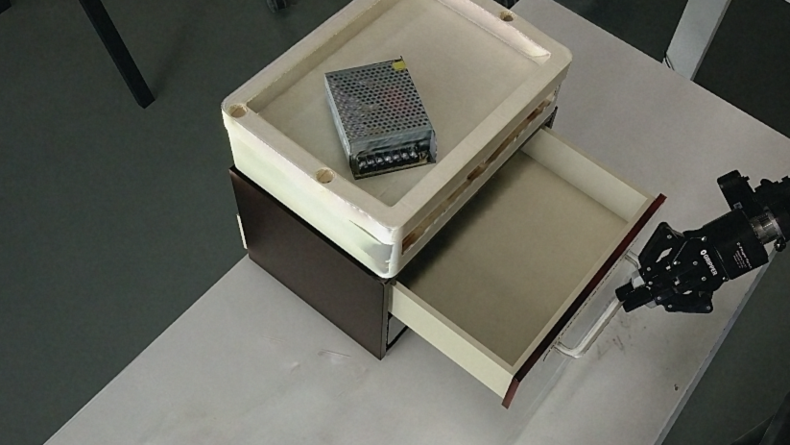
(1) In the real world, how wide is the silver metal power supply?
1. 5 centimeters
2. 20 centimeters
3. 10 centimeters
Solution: 3
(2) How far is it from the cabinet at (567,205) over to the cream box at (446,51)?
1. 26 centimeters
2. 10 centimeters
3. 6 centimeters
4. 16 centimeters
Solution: 1
